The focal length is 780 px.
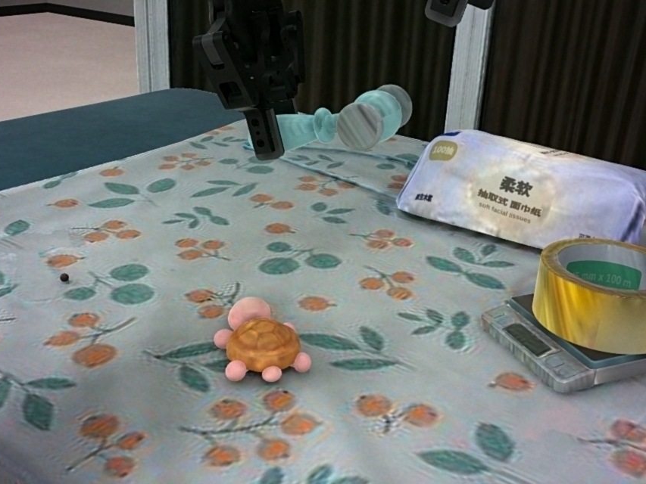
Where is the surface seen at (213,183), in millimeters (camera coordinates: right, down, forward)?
(-120, -64, 855)

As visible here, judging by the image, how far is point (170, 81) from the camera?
4.667ft

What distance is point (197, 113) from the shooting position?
3.720 ft

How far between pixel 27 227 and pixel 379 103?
36.8 cm

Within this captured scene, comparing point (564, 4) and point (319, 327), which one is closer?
point (319, 327)

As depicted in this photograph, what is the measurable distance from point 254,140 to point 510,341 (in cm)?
23.8

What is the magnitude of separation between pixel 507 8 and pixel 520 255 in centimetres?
54.4

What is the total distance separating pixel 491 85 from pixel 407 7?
176 millimetres

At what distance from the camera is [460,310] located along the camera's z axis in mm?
608

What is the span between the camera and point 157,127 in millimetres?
1054

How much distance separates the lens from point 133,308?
0.588 metres

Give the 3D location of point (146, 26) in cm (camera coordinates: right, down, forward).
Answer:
(-31.0, -38.0, 136.9)

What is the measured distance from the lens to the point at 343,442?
0.453 meters

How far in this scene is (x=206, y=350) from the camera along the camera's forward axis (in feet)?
1.767

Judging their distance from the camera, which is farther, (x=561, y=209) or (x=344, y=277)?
(x=561, y=209)

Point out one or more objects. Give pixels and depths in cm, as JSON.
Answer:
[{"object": "thin rod", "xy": [371, 188], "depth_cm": 84.9}, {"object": "silver scale", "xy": [538, 346], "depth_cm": 53.8}, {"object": "toy turtle", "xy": [254, 342], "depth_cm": 50.8}, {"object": "light blue toy hammer", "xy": [387, 111], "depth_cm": 54.9}]

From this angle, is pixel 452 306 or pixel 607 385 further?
pixel 452 306

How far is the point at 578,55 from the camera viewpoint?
1.070 meters
